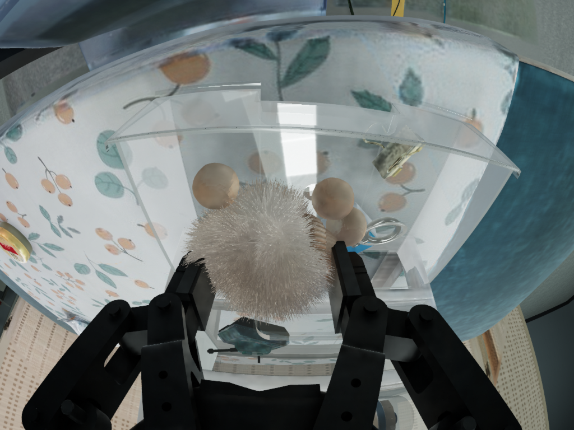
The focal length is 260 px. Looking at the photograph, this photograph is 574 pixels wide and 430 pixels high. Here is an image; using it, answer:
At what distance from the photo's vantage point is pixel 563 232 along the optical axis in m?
0.232

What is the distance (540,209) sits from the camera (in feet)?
0.657

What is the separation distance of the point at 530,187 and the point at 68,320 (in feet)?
2.910

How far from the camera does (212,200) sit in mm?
91

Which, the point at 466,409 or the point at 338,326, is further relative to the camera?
the point at 338,326

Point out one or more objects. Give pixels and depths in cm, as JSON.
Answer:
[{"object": "round gold tin", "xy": [22, 239], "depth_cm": 24.2}]

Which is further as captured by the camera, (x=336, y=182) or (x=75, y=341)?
(x=336, y=182)

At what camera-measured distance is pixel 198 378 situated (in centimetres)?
6.6

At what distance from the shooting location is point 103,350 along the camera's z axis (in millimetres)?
59

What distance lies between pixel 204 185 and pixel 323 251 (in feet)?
0.172

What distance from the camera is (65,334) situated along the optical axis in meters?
0.679

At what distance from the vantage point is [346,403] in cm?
4.6

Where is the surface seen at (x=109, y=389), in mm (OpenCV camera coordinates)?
(-58, 57, 58)

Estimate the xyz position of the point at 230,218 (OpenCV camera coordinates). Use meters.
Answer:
(-0.020, 0.001, 0.092)

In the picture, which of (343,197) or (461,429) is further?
(343,197)

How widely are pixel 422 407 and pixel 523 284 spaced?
0.495 meters

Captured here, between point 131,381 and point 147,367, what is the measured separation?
0.114 feet

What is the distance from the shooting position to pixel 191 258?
0.100m
